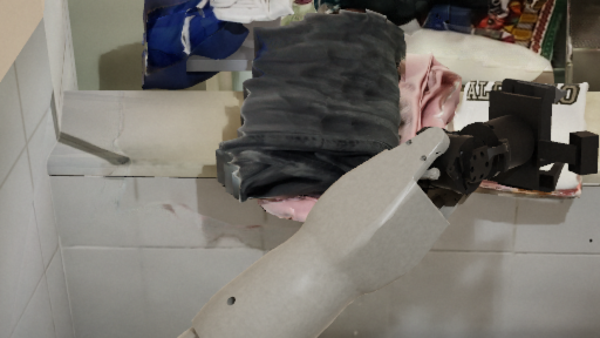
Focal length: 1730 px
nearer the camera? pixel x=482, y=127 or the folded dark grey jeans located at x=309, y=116 pixel x=482, y=127
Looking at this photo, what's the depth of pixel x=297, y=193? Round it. 2.2 metres
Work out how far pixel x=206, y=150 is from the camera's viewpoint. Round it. 2.3 metres
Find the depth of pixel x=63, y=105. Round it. 2.3 metres
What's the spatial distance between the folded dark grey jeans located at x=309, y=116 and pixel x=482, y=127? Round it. 0.4 metres
